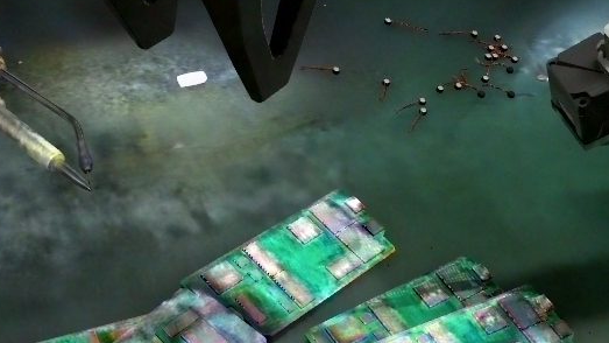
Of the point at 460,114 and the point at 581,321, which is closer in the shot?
the point at 581,321

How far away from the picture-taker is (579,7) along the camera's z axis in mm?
530

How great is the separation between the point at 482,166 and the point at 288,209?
0.340 ft

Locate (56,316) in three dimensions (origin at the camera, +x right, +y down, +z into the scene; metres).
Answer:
(-0.092, 0.054, 0.321)

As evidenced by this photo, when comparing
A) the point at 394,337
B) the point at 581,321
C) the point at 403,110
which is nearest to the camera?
the point at 394,337

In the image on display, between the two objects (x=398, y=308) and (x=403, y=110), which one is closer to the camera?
(x=398, y=308)

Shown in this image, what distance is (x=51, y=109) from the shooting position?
1.221 ft

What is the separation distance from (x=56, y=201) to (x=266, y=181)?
0.090 metres

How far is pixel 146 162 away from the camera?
1.246 ft

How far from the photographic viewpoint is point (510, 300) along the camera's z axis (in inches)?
14.25

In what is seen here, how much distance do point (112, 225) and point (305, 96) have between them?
0.123 metres

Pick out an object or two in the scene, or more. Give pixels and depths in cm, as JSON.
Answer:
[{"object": "green circuit board", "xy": [291, 281], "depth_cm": 34.6}]

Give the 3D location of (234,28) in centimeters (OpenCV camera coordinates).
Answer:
(-1.9, -3.8, 23.5)

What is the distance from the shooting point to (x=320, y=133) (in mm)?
414

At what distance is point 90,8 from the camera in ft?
1.442

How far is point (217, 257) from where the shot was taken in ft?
1.162

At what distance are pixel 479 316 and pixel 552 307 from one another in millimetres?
36

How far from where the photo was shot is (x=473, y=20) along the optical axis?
499mm
